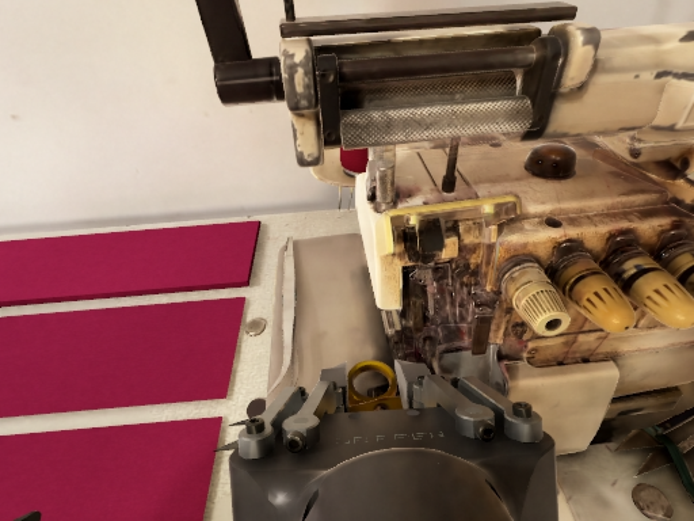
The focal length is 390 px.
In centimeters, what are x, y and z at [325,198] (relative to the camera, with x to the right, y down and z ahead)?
(-3.3, -9.6, 60.4)

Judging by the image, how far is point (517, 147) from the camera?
247 millimetres

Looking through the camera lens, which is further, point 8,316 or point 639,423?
point 8,316

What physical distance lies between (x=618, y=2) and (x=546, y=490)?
576mm

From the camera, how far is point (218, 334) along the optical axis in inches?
14.94

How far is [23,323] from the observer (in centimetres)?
40.5

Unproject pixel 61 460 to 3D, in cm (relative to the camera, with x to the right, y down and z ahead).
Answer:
(-21.5, 15.0, 29.3)

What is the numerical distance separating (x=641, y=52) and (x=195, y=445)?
13.33 inches

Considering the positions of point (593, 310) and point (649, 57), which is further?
point (593, 310)

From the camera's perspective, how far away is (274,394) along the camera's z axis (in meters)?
0.23

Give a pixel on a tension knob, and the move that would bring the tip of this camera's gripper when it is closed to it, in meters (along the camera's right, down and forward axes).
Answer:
(544, 308), offset (0.073, -0.041, -0.058)

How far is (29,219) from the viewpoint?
1.951 ft

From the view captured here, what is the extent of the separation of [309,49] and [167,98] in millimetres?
478

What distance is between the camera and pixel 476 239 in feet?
0.64

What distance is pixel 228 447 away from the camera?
19.2cm

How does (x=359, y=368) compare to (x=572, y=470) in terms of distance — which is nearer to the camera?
(x=359, y=368)

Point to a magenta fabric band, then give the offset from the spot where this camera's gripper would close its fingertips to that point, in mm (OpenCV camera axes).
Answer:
(172, 354), offset (-176, 26, 136)

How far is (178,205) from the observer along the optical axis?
59.6 cm

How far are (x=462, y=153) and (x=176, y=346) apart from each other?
12.01 inches
